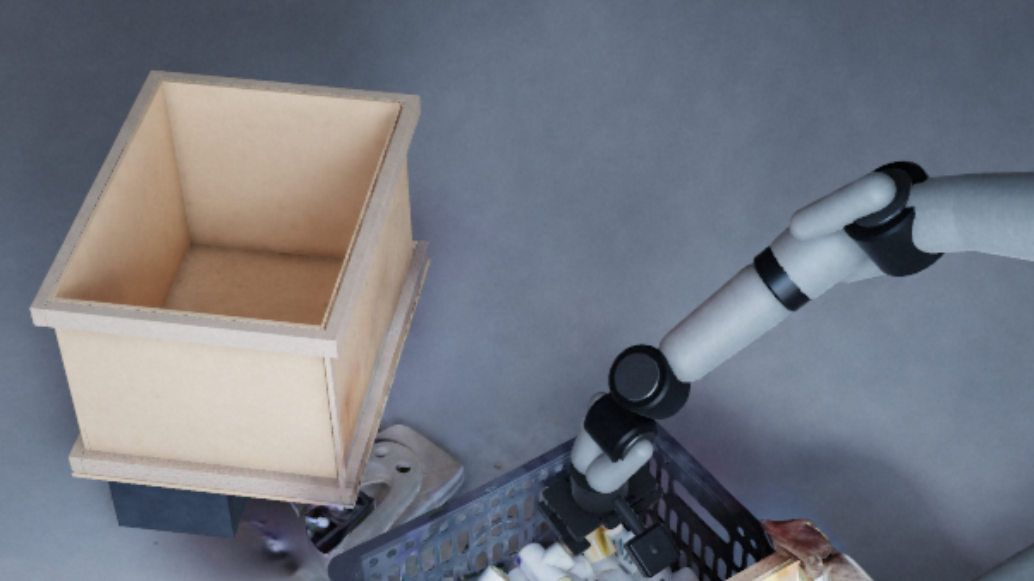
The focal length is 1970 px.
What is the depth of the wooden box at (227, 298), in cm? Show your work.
Real size ≈ 47.8 cm
Opposite edges: (205, 491), (253, 79)
Size in pixels = √((253 - 205)² + (491 - 79)²) = 415 px
Depth = focal length × real size / size in pixels = 1970 × 47.8 / 415 = 226.9 cm
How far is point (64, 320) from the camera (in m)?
1.980
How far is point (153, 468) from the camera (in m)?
2.122
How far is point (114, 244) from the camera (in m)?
2.143
